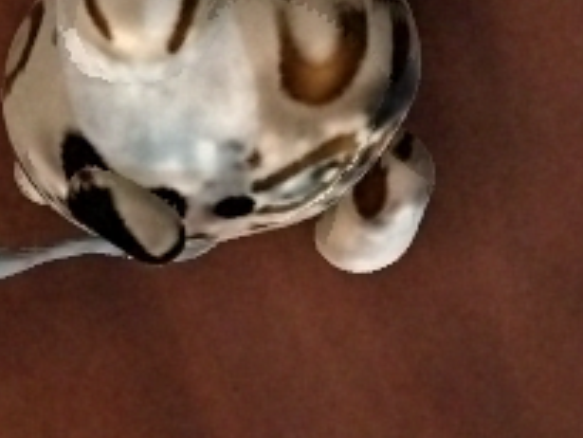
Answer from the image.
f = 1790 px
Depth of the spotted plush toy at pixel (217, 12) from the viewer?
It's 173 millimeters away.
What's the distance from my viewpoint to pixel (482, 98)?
Roughly 210 millimeters from the viewpoint.
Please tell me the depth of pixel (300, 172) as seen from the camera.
About 179 millimeters.
